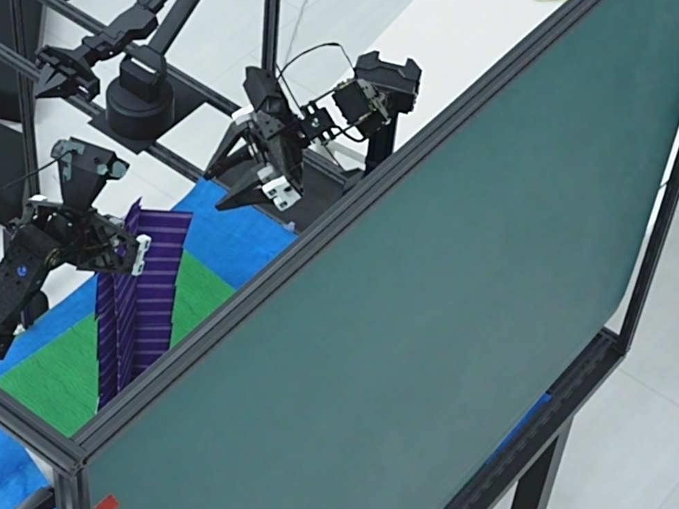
[request] Depth reading at the spot at pixel x=422, y=507?
[reply] 2.28 m
[request] How far is the spot at pixel x=104, y=136 from me, looking through this camera?
[reply] 3.98 m
[request] Depth order question: does the spot at pixel x=650, y=189 come after the spot at pixel x=481, y=168 going away from the camera? Return a boolean.
[reply] true
[request] Identify whichever of the spot at pixel x=135, y=39 and the spot at pixel x=162, y=302 lies farther from the camera.
[reply] the spot at pixel x=135, y=39
[request] How far does the camera sit from the spot at pixel x=115, y=119?
[reply] 2.89 m
